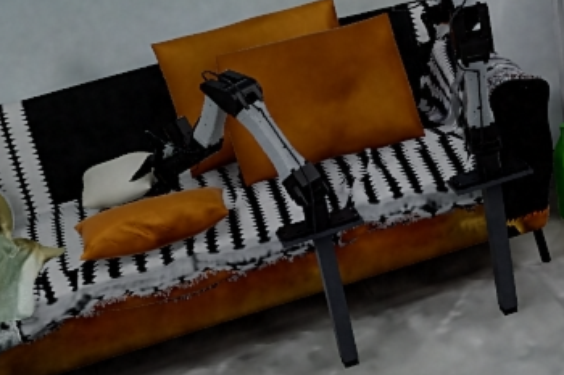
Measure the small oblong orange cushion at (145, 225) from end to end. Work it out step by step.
Actual size ≈ 36.1 cm
Edge pixels: (82, 241), (225, 205)
Size in pixels = √((225 − 82)² + (241 − 205)²) = 147 px
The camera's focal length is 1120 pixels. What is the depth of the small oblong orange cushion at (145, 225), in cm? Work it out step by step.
Depth = focal length × actual size ÷ size in pixels = 1120 × 36.1 ÷ 147 = 275.0 cm
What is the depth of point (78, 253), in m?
2.89
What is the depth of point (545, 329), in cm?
297.6
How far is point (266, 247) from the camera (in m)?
2.89
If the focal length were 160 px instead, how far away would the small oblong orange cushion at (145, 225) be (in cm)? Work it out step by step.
Depth = focal length × actual size ÷ size in pixels = 160 × 36.1 ÷ 147 = 39.3 cm
